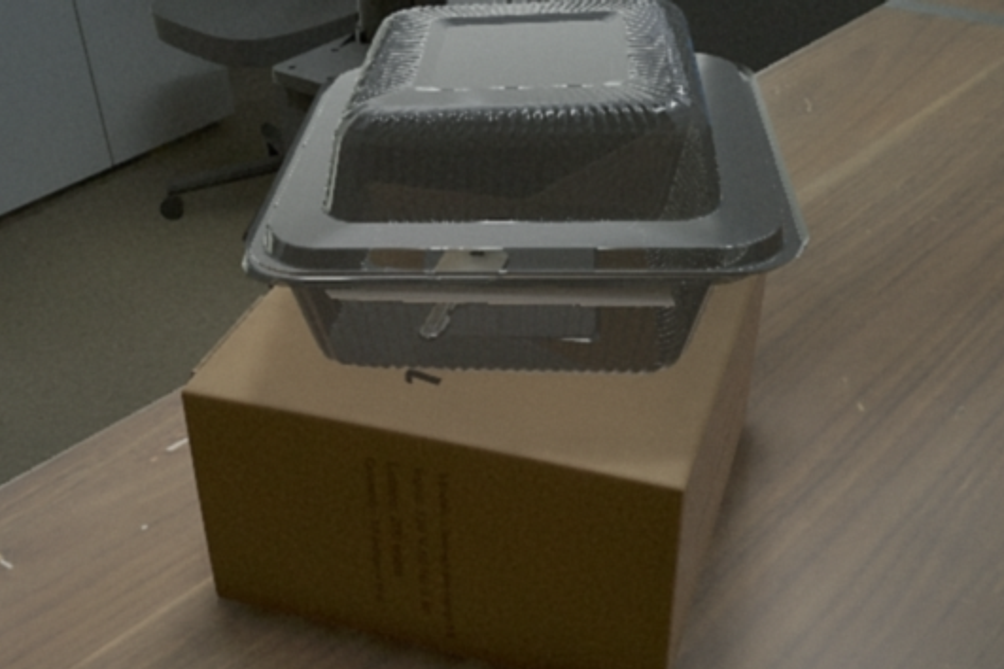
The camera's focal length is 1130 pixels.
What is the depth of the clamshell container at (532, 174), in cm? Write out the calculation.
True size ≈ 14.8 cm
Opposite edges: (272, 187), (792, 187)
Size in pixels = 792 − 272 = 520 px
Depth = focal length × true size ÷ size in pixels = 1130 × 14.8 ÷ 520 = 32.2 cm
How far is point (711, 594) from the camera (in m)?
0.37
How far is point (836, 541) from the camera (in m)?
0.39
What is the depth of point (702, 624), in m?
0.36
